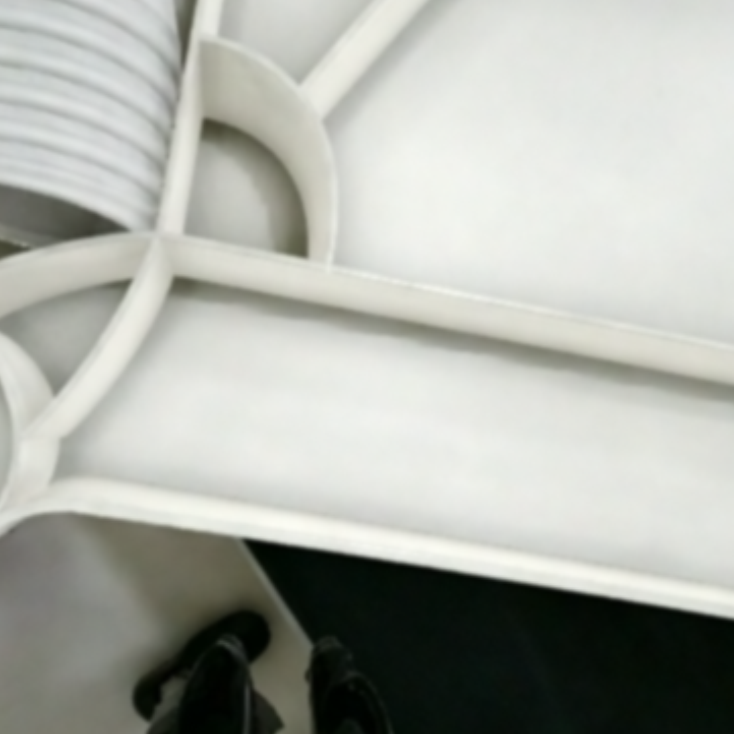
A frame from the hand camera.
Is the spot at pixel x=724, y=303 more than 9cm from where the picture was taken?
Yes.
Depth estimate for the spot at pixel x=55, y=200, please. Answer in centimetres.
16.9cm.
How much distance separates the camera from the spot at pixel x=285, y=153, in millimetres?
178mm.
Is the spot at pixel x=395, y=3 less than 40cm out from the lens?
Yes.
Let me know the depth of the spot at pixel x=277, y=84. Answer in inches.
6.0in.
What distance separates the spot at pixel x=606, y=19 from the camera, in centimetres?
20.3cm.
